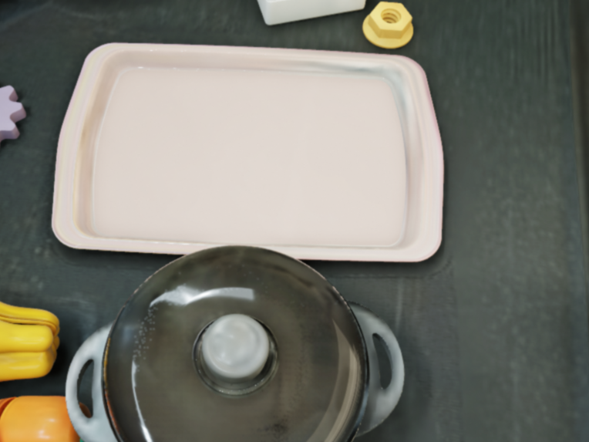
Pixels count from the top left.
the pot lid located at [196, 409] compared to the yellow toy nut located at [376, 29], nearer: The pot lid.
